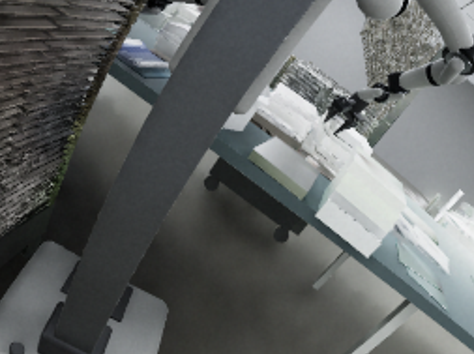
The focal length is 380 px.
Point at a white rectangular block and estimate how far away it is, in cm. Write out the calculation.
Pixel: (345, 225)
Edge pixels: (323, 194), (368, 256)
Span in the image = sqrt((368 - 323)^2 + (256 - 194)^2) = 77 px
Actual span: about 20.2 cm
Distance = focal length * actual span / span in the image = 380 * 20.2 / 77 = 99.7 cm
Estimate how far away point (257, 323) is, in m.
1.68
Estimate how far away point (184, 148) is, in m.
0.52
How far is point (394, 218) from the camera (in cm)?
85.5
